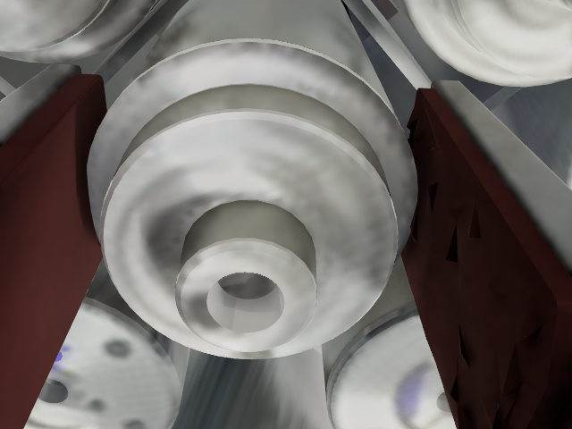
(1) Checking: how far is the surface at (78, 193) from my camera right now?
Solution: roughly 6.3 cm
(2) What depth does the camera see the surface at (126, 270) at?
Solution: roughly 6.1 cm
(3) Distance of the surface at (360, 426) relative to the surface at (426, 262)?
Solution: roughly 4.1 cm
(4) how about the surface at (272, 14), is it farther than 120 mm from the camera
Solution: no
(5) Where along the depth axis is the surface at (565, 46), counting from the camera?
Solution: roughly 6.9 cm
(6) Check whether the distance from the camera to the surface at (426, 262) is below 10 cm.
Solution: yes
